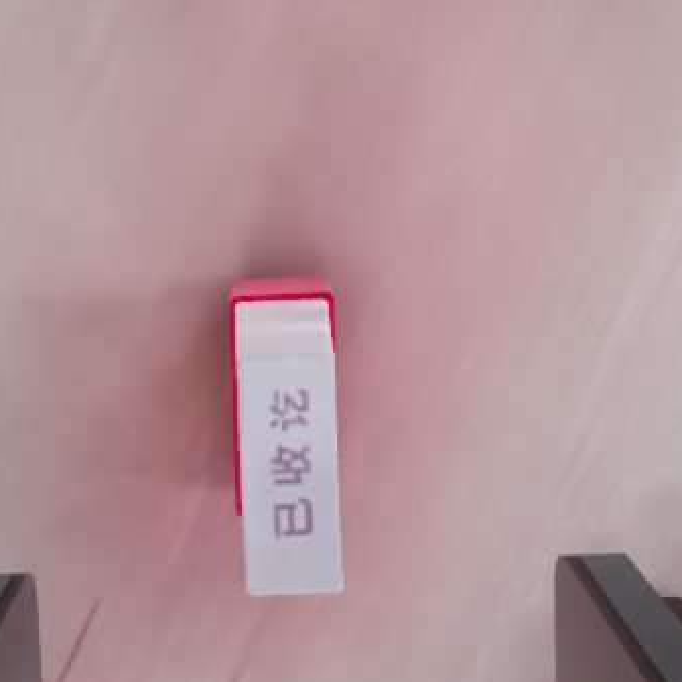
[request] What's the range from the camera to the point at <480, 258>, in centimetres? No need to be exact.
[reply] 25 cm
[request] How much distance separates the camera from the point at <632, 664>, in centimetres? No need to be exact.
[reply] 12 cm
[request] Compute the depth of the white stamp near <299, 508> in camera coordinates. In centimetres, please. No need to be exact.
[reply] 19 cm
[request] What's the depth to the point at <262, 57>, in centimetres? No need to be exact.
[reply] 24 cm
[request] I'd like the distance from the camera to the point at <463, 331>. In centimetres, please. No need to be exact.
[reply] 25 cm
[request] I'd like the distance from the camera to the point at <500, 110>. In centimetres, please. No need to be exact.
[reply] 25 cm
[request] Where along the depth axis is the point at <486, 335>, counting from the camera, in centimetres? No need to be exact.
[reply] 25 cm
